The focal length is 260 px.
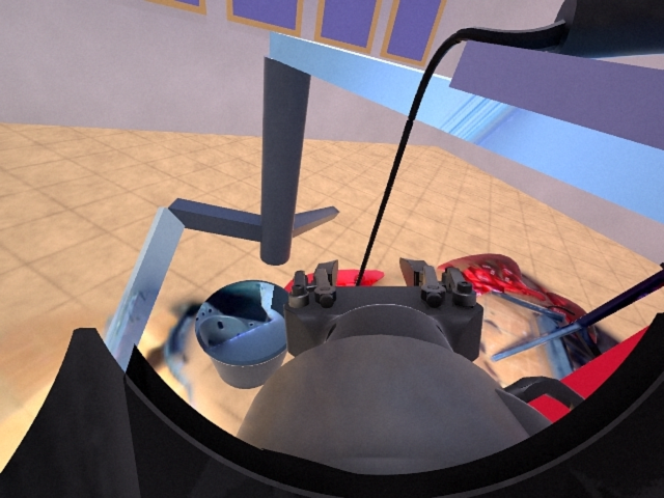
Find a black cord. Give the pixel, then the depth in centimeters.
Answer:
(489, 35), 13.5 centimeters

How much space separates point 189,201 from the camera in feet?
2.500

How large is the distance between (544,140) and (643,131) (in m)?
0.139

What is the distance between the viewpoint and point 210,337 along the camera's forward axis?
2.673ft

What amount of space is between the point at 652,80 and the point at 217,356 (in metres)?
0.779

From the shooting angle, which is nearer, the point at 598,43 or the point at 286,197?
the point at 598,43

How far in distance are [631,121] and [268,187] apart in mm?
653

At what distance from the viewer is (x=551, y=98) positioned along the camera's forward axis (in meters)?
0.096

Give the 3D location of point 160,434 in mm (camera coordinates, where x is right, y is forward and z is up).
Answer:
(-9, 13, -10)

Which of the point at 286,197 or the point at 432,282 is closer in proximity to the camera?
the point at 432,282

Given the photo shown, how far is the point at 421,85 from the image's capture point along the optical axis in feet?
0.611

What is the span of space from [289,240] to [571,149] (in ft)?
2.266

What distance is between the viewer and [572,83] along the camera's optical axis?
9.0 centimetres

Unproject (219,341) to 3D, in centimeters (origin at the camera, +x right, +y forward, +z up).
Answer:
(-35.3, 81.0, -29.1)

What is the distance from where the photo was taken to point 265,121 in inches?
22.95

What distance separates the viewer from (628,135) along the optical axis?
82 mm

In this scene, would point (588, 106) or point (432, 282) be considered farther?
point (432, 282)

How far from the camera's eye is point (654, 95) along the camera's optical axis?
7.7 centimetres
